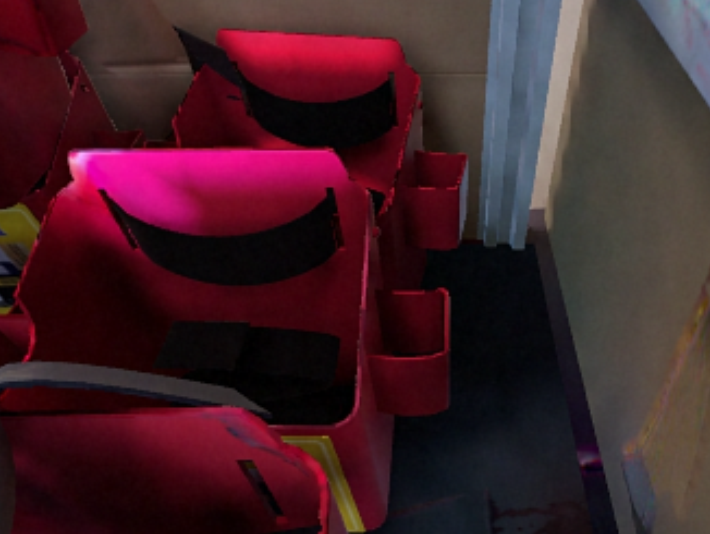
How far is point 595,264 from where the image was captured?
0.30m

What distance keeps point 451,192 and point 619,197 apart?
9.6cm

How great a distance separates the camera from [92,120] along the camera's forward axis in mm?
404

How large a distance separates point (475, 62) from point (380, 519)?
0.31 meters

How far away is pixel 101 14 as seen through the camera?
39.1 cm

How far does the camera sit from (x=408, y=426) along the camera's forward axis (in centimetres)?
30.6

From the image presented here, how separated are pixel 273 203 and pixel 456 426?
0.564ft

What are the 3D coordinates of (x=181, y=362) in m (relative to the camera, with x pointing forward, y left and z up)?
(0.257, 0.082, -0.051)

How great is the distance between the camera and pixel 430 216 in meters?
0.31

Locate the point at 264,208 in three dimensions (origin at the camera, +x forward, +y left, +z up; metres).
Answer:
(0.263, 0.040, 0.024)

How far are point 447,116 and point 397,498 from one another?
0.906ft

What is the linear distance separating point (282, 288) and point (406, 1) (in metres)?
0.20

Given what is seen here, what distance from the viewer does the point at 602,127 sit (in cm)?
29.9

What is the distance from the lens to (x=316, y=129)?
376 millimetres

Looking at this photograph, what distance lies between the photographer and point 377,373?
21.3 cm

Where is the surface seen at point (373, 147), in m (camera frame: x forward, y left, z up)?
(0.386, -0.020, 0.081)

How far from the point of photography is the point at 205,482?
12.2cm
